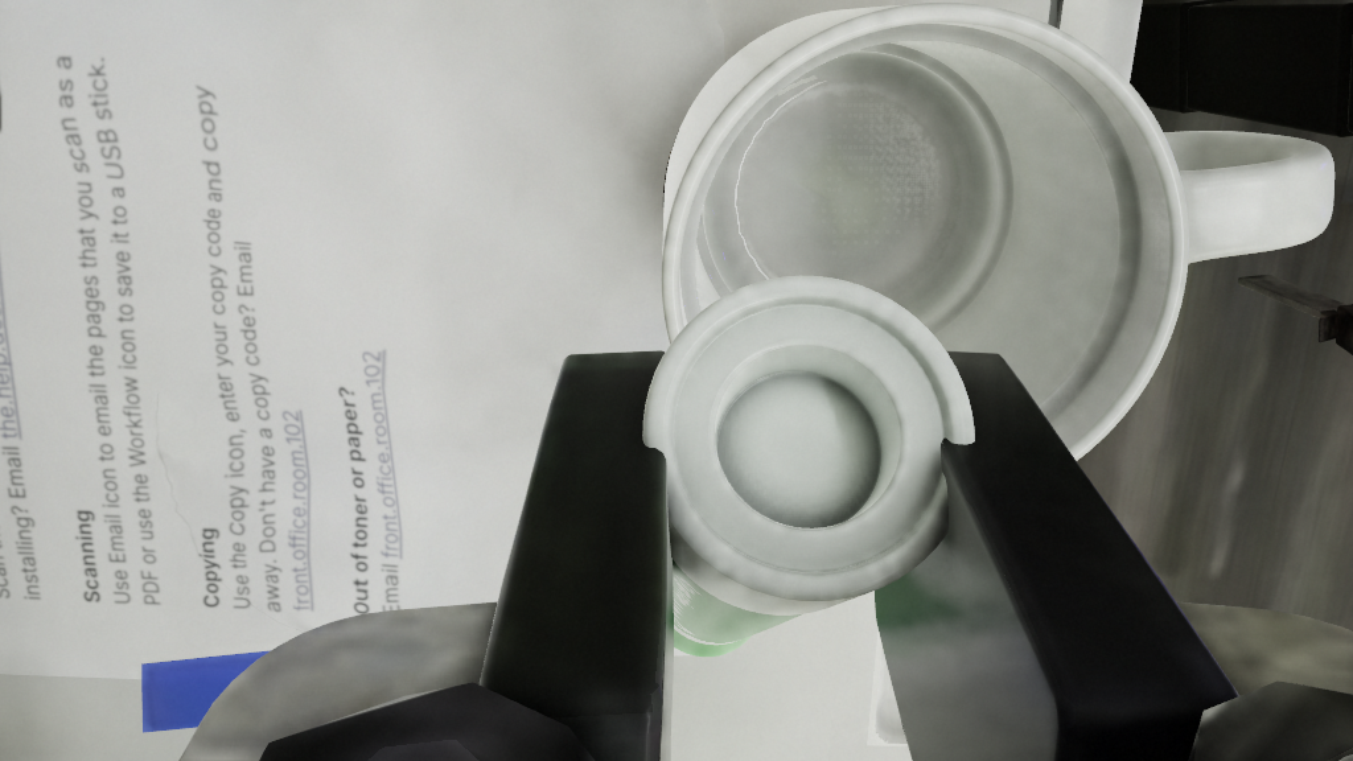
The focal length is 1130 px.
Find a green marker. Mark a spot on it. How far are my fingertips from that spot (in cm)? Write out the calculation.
Where the fingertips would meet: at (776, 487), depth ≈ 8.0 cm
Green marker: at (818, 407), depth ≈ 6.8 cm
Ahead = object depth − fingertip depth = 6.8 − 8.0 = -1.2 cm
Right of the fingertips ≈ 0.1 cm
Down from the fingertips ≈ -0.6 cm
Distance = √(ahead² + right² + down²) = √((-1.2)² + 0.1² + (-0.6)²) = 1.3 cm
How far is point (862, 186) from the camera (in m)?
0.275
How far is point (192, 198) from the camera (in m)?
0.298
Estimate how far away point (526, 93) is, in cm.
28.9
